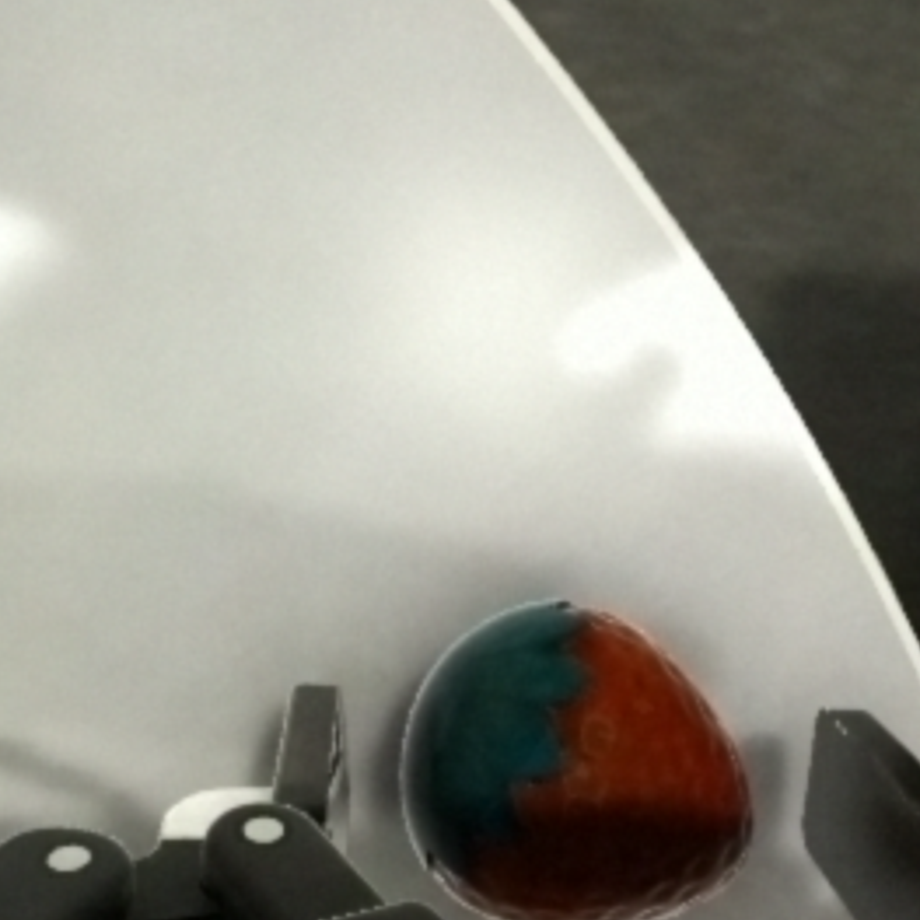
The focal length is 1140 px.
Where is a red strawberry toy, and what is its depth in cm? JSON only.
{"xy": [526, 722], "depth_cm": 13.8}
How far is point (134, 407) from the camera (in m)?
0.17
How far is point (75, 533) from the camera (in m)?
0.17
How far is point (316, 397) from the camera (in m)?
0.17
